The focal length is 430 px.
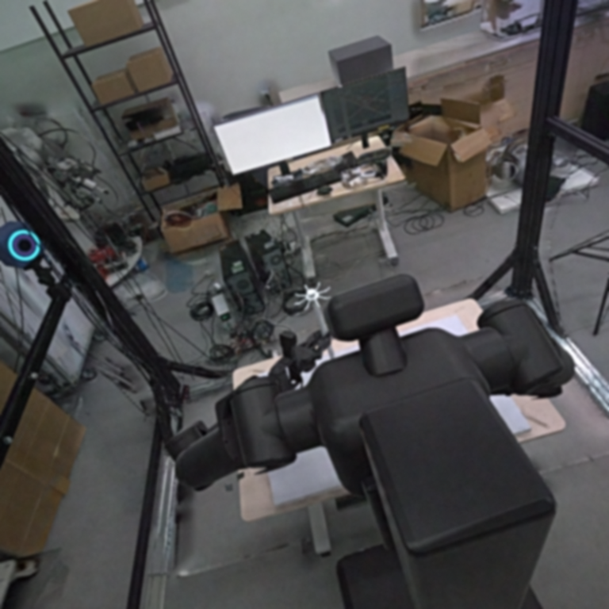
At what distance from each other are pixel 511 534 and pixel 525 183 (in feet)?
6.54

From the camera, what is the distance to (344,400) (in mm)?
631

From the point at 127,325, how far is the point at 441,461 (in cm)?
194.1

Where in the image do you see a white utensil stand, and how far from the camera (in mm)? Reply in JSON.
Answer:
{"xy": [309, 296], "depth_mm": 1246}

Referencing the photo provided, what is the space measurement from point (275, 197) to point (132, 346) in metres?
1.19

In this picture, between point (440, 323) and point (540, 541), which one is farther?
point (440, 323)

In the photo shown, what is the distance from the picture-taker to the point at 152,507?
2047mm

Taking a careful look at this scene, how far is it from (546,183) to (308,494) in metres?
1.72

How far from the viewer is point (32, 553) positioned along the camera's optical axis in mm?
1964

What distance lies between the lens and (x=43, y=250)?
1.62 metres

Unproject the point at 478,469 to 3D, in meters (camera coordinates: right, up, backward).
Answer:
(0.171, -0.163, -0.421)

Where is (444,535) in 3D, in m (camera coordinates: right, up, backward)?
(0.127, -0.210, -0.388)

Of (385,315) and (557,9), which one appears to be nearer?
(385,315)

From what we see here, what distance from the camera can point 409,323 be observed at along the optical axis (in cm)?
166.9

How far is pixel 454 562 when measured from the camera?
0.41 meters

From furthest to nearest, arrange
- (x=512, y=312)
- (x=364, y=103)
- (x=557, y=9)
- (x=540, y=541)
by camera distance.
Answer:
(x=364, y=103), (x=557, y=9), (x=512, y=312), (x=540, y=541)

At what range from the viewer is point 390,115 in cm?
255.3

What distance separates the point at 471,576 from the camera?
1.502 feet
